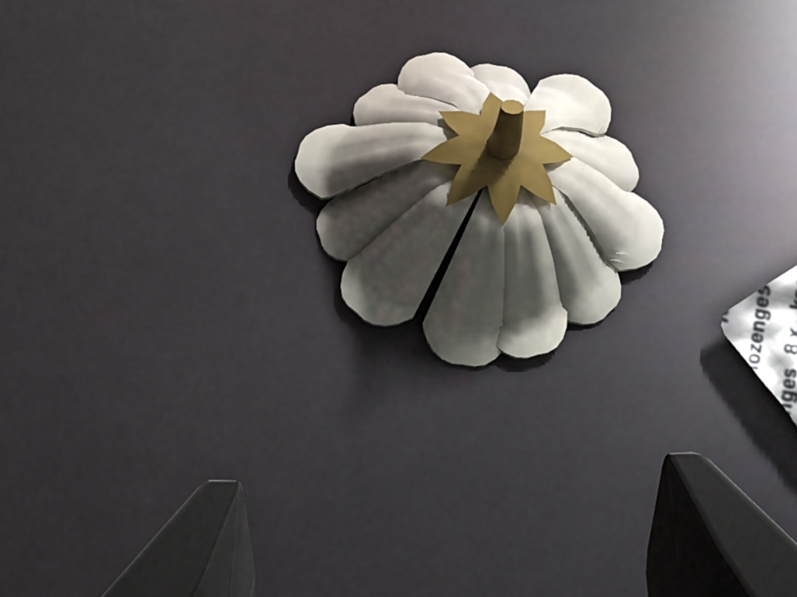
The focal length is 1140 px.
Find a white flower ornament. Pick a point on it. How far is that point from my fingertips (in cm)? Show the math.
Where the fingertips would meet: at (449, 520), depth ≈ 9.7 cm
White flower ornament: at (559, 223), depth ≈ 18.4 cm
Ahead = object depth − fingertip depth = 18.4 − 9.7 = 8.7 cm
Right of the fingertips ≈ 1.9 cm
Down from the fingertips ≈ -3.7 cm
Distance = √(ahead² + right² + down²) = √(8.7² + 1.9² + (-3.7)²) = 9.6 cm
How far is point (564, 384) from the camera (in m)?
0.194
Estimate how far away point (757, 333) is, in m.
0.190
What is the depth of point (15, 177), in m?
0.208
